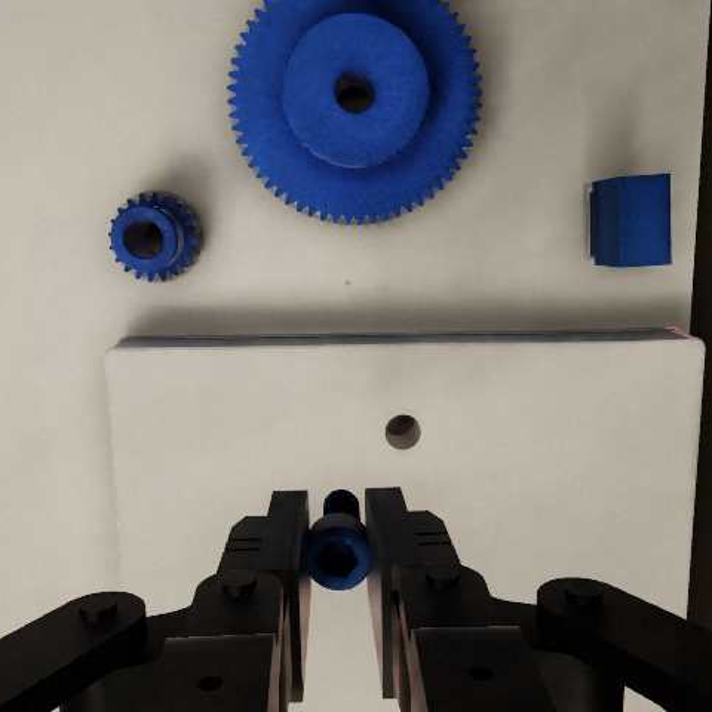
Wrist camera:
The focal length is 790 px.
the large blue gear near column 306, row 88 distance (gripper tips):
10.3 centimetres.
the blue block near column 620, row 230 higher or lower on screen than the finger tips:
Higher.
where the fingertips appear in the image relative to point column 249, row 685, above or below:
Above.
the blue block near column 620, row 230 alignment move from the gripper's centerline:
Right 6.6 centimetres, up 5.8 centimetres.
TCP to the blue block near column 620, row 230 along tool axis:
4.3 centimetres.
